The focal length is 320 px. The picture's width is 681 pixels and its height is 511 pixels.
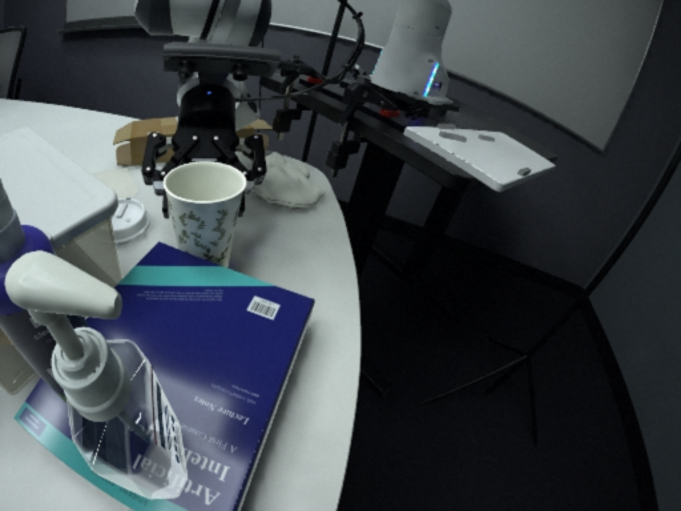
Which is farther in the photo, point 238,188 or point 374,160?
point 374,160

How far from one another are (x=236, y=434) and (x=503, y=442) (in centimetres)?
120.7

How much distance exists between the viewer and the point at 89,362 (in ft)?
0.268

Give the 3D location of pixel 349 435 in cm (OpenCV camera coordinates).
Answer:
(0.8, 16.1, 25.9)

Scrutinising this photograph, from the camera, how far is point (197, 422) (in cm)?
19.4

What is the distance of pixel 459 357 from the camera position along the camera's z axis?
1.278 meters

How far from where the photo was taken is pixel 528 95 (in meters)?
1.254

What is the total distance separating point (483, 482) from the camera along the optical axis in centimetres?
85.0

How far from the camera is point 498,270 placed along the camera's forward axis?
1886 millimetres

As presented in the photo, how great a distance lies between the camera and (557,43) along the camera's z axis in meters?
1.056

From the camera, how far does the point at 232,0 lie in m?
0.287

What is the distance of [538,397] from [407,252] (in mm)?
1032

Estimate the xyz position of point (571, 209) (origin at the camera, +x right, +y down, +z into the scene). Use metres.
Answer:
(1.363, -0.271, 1.561)

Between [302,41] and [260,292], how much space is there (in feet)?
4.853

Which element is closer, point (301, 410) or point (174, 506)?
point (174, 506)

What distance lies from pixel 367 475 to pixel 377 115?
0.964m

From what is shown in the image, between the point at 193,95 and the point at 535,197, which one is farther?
the point at 535,197
